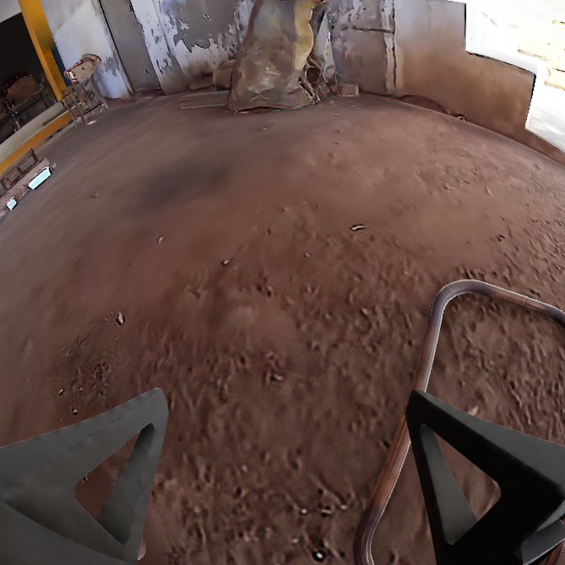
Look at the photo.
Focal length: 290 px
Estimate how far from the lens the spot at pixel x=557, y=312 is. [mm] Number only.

328

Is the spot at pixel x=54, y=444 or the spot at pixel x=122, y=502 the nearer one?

spot at pixel x=54, y=444

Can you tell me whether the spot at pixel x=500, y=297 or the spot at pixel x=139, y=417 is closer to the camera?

spot at pixel x=139, y=417

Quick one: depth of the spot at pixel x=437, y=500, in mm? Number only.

68

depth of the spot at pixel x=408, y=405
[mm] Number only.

103

